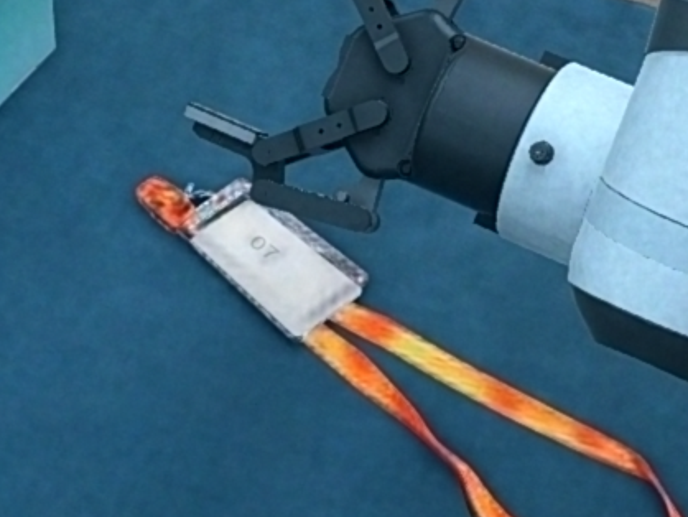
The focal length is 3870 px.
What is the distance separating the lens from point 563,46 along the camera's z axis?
2.21 m

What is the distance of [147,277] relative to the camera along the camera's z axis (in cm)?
209.6

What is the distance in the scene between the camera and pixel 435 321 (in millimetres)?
2088

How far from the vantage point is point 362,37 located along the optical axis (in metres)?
1.81

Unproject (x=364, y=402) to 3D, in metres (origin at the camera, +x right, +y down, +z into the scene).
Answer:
(0.011, 0.076, 2.054)

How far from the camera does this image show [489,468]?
2.03 metres

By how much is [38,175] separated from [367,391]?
0.23m

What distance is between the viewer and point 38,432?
2033 millimetres

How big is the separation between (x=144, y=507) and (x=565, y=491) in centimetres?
22.0

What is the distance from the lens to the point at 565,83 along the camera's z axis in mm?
1769

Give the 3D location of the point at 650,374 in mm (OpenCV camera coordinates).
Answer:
(164, 62, 2074)

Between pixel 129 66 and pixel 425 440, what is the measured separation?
297mm

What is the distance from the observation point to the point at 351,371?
2.06 meters

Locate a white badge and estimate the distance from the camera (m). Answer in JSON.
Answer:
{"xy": [260, 241], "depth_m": 2.105}
